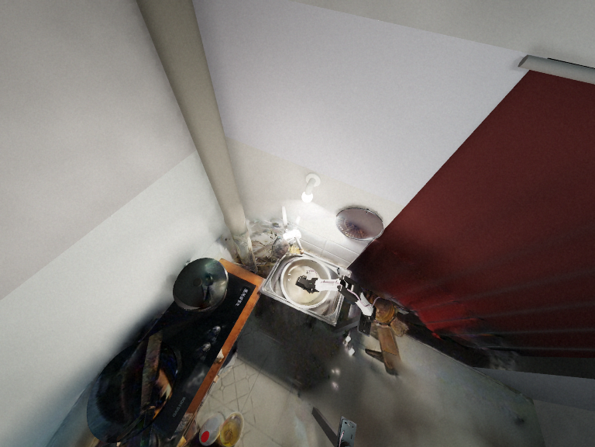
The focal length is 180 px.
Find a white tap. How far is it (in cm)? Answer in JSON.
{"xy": [287, 233], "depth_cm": 107.0}
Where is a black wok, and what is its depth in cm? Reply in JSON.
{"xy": [113, 420], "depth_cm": 76.3}
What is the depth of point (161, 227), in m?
0.843
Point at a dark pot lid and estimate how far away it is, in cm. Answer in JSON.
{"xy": [191, 288], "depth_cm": 92.4}
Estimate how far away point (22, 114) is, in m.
0.396
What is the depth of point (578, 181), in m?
0.510
